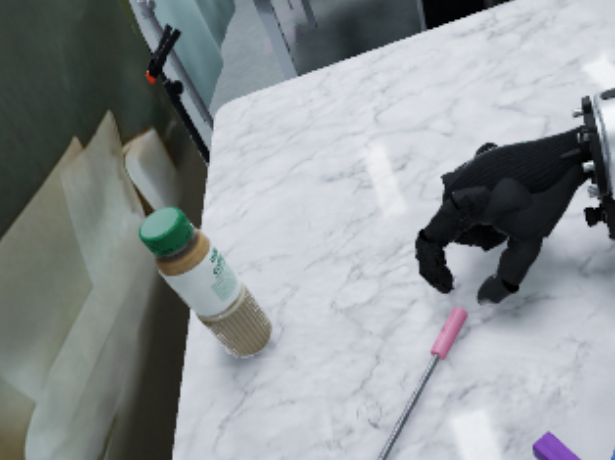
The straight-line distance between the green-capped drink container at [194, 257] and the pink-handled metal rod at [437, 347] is 22 centimeters.
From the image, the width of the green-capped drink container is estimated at 5 centimeters.
